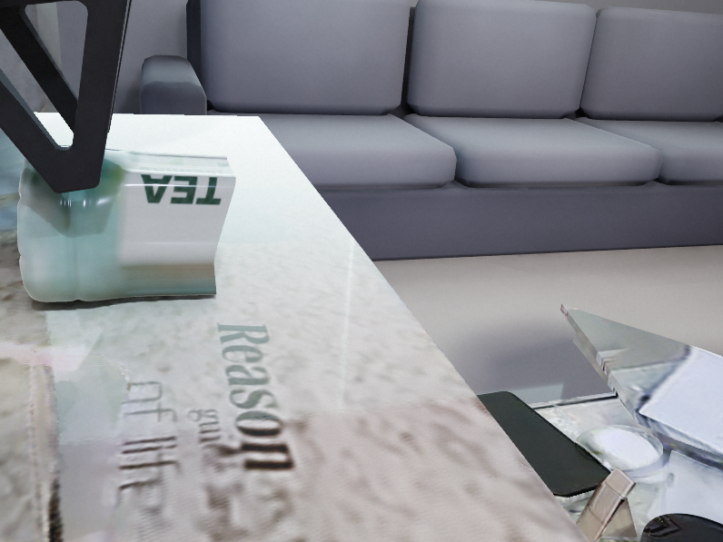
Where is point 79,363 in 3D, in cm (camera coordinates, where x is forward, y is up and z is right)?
(23.3, -3.3, -10.2)

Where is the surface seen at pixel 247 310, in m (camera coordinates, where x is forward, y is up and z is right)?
(0.282, -0.017, -0.050)

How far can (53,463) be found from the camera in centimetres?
18.6

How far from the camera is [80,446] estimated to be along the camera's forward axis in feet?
0.635

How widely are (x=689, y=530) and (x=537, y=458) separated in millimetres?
146

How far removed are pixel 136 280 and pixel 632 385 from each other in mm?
622

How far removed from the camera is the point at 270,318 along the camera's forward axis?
0.277 meters

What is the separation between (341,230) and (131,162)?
0.149 m

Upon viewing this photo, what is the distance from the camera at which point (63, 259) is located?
24.3 centimetres

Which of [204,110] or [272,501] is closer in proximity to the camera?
[272,501]

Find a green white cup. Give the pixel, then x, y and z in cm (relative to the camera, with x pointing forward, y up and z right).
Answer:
(162,224), at (25.5, 1.8, -7.9)

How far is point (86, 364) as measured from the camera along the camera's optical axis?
23.3 centimetres

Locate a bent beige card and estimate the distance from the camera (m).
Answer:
(609,508), 0.544 m

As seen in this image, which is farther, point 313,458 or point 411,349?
point 411,349

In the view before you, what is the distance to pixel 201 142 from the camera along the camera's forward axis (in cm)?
56.8

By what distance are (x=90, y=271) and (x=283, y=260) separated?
0.109 metres

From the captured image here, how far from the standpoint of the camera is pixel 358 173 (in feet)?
6.956

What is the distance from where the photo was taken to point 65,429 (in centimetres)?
20.0

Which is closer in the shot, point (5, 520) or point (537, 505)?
point (5, 520)

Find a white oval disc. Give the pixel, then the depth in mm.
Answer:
[606,443], 670 mm
